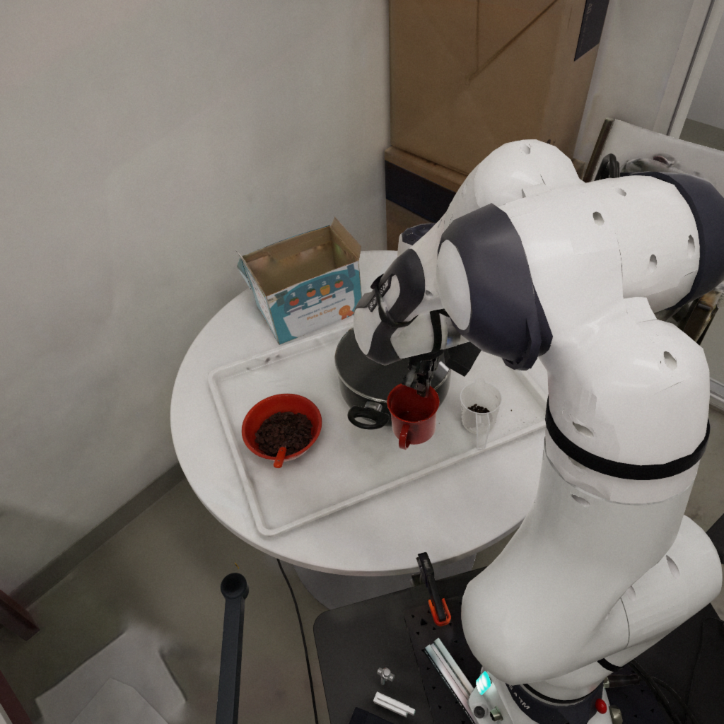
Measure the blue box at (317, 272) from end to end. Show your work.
Real span ≈ 28.1 cm
Edges: (254, 298), (359, 256)
Span in pixels = √((359 - 254)² + (298 - 256)²) = 113 px
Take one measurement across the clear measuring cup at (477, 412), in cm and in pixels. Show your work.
Real span ≈ 7.4 cm
Edges: (461, 407), (496, 418)
Span in pixels = √((496 - 461)² + (418 - 407)²) = 37 px
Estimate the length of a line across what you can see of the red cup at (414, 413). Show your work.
Real span ≈ 8.4 cm
Edges: (391, 419), (437, 409)
Span in pixels = √((437 - 391)² + (419 - 409)²) = 47 px
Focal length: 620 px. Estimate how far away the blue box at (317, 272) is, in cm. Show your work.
Distance = focal length × real span / span in pixels = 620 × 28.1 / 113 = 154.2 cm
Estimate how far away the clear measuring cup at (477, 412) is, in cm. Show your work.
Distance = focal length × real span / span in pixels = 620 × 7.4 / 37 = 124.0 cm
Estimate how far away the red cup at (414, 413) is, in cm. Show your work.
Distance = focal length × real span / span in pixels = 620 × 8.4 / 47 = 110.8 cm
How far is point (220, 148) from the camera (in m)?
1.571
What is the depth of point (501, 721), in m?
0.790
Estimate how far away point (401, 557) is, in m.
1.114
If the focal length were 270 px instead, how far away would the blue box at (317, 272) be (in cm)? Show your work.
Distance = focal length × real span / span in pixels = 270 × 28.1 / 113 = 67.1 cm
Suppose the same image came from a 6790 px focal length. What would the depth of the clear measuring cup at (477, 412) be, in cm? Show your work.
Distance = focal length × real span / span in pixels = 6790 × 7.4 / 37 = 1358.0 cm
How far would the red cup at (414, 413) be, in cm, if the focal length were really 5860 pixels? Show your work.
Distance = focal length × real span / span in pixels = 5860 × 8.4 / 47 = 1047.3 cm
